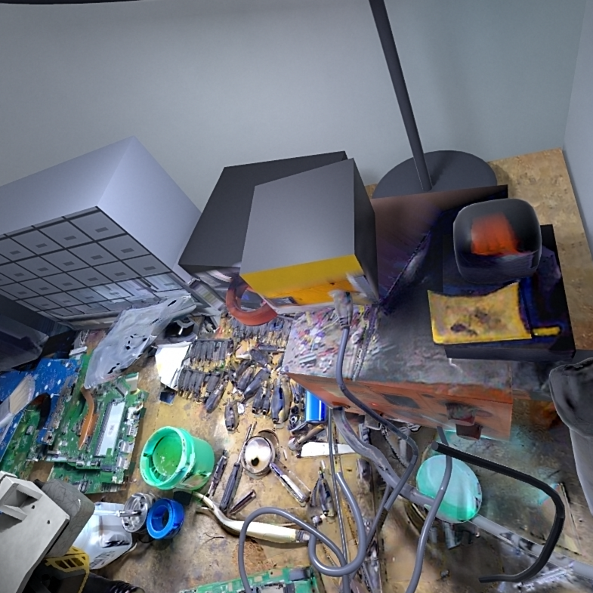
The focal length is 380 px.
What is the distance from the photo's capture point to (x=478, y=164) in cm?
47.1

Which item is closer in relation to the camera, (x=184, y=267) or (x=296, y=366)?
(x=296, y=366)

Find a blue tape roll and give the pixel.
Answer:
(152, 521)

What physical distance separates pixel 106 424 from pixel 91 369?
3.59 inches

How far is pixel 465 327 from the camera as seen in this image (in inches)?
10.51

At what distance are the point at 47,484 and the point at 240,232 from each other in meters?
0.317

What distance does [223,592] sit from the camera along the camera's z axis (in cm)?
40.3

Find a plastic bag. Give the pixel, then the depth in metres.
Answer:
(121, 347), 0.547 metres

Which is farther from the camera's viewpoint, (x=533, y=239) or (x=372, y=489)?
(x=372, y=489)

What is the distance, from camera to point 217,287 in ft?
1.733

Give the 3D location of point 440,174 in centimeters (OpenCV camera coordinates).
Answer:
(18.2, -15.6, 48.6)

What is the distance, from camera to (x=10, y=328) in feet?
1.776

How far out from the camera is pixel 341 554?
0.312 meters

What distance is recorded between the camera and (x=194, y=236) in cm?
50.8

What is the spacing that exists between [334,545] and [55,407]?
46.8 centimetres

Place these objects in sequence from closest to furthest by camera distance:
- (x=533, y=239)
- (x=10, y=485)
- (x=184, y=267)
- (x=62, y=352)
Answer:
(x=533, y=239), (x=10, y=485), (x=184, y=267), (x=62, y=352)

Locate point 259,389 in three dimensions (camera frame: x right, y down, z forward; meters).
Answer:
(-0.049, 0.117, 0.490)

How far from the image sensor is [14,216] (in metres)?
0.446

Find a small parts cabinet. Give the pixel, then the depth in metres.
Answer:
(87,240), 0.436 metres

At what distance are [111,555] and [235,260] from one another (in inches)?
14.88
